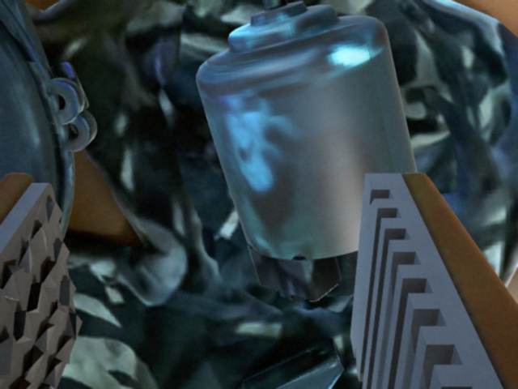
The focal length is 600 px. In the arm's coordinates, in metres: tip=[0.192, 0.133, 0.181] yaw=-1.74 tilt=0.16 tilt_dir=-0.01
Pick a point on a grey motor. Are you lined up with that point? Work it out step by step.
Grey motor: pixel (270, 120)
Spot straight below the gripper: (252, 102)
Gap right in the picture ≈ 0.005 m
Gap up in the picture ≈ -0.005 m
Picture right, in the arm's axes = (cos(yaw), sin(yaw)) = (cos(-1.74), sin(-1.74)) = (-0.168, -0.986)
Picture up, in the arm's axes = (-sin(yaw), cos(yaw)) = (0.986, -0.168)
Move = gap right * picture right + gap up * picture up = 0.005 * (-0.168, -0.986) + (-0.005) * (0.986, -0.168) = (-0.006, -0.004) m
Target = tip + move = (0.192, 0.133) + (-0.006, -0.004) = (0.186, 0.129) m
Distance to move = sqrt((-0.006)^2 + (-0.004)^2) = 0.007 m
Lined up (within 0.02 m)? 0.007 < 0.02, so yes
